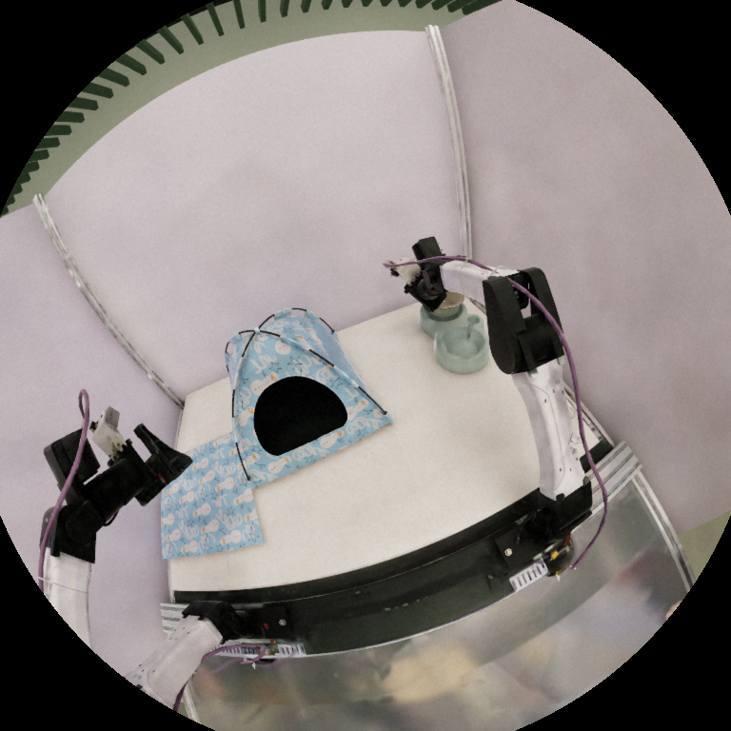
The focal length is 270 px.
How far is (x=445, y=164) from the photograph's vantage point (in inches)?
25.16

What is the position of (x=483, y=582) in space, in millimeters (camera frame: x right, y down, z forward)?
(211, 389, 347)

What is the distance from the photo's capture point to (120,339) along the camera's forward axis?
636mm

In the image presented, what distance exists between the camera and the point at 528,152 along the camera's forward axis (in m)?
0.399

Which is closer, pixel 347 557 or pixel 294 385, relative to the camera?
pixel 347 557

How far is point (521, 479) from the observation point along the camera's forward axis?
462 mm

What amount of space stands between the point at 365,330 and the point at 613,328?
2.352 ft

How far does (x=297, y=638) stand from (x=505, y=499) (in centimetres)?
50.1

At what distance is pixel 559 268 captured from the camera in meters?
0.501

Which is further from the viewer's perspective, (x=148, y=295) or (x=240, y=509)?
(x=148, y=295)

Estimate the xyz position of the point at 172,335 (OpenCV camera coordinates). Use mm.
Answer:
(-643, -100, 747)

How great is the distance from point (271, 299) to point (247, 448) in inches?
18.33

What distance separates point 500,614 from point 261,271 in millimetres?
992

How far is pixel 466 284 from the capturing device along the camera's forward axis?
0.406 m

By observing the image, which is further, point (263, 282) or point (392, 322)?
point (392, 322)

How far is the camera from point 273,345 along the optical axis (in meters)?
0.535

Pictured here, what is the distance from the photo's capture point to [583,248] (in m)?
0.403
